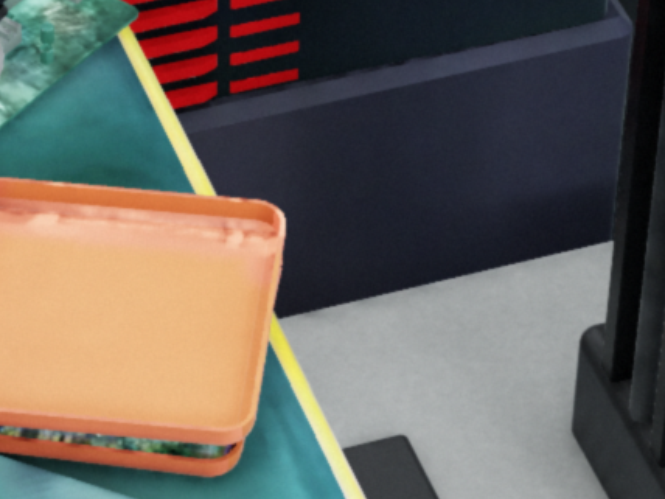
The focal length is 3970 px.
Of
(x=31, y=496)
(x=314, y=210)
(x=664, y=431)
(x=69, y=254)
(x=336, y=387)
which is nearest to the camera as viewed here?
(x=31, y=496)

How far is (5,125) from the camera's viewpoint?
1.654m

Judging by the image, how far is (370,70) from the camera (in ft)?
7.921

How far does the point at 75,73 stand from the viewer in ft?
5.507

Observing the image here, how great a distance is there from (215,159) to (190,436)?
92.8cm

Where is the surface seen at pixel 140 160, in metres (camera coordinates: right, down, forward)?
(-0.079, -0.037, 1.640)

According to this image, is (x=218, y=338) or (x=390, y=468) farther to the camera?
(x=390, y=468)

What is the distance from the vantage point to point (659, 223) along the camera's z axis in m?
2.073

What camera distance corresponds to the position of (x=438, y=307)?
2360mm

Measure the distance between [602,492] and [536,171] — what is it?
318 millimetres

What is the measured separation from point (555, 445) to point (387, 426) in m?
0.097

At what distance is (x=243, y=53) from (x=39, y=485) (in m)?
0.951

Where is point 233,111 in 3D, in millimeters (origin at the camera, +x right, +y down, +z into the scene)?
(-59, -83, 2390)

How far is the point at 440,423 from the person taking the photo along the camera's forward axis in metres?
2.291

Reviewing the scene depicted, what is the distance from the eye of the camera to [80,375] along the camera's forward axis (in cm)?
151.5

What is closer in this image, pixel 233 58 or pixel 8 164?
pixel 8 164

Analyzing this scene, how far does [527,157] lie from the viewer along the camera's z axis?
2.499 metres
